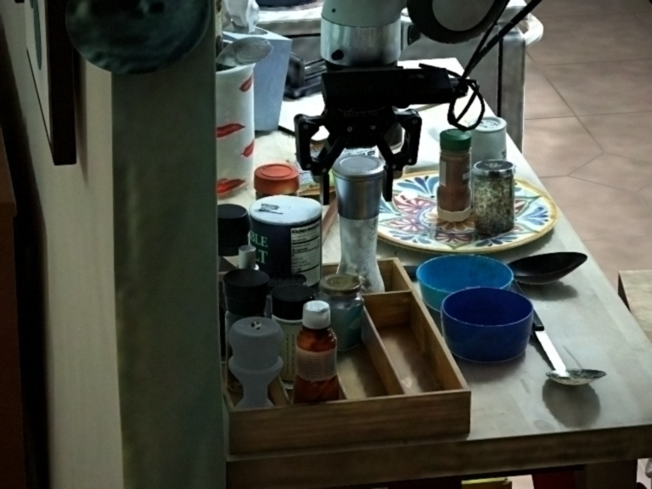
Checking: how far is the small jar at (486,220) from my camera right now? A rough figure will do. Tell me briefly. Close to 3.2m.
Camera distance of the dark blue bowl at (472,329)? A rough figure will do. Answer in a sentence. Its depth is about 2.9m.
If you measured straight from the reddish-brown bottle at (310,364) to the dark blue bowl at (472,329) with a ruler, what would you get? A rough figure will do. Answer in a sentence. It comes to 0.3m.
Give me the depth of point (368,10). A rough figure will do. Tell me briefly. 2.8m or so.
Range to the reddish-brown bottle at (310,364)? A rough figure will do. Answer in a sentence. The depth is 2.7m.
Which is nearer in depth, point (47,345) or point (597,443)? Tell me briefly. Point (597,443), by the look of it.
